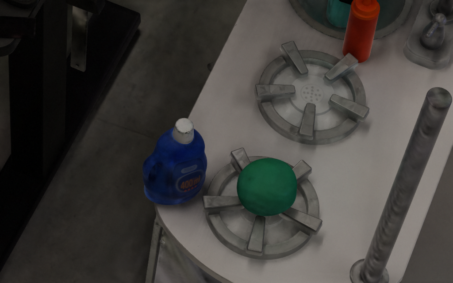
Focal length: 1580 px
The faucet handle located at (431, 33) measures 0.03 m across.
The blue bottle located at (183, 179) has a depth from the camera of 1.75 m.
